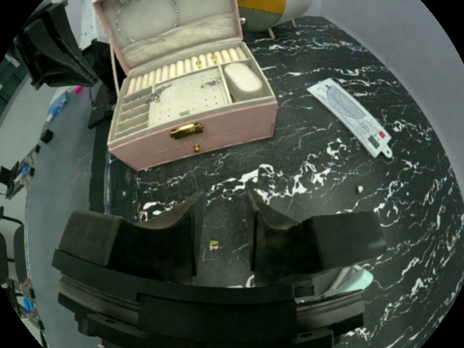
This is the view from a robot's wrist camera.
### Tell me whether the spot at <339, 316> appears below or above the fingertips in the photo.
below

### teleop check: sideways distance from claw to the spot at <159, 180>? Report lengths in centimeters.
left by 10.9

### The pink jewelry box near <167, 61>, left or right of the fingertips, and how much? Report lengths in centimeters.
left by 11.3

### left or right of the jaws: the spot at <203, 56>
left

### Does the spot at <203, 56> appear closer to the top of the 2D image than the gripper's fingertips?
yes

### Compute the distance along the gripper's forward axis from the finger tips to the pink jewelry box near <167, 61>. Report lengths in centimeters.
23.6

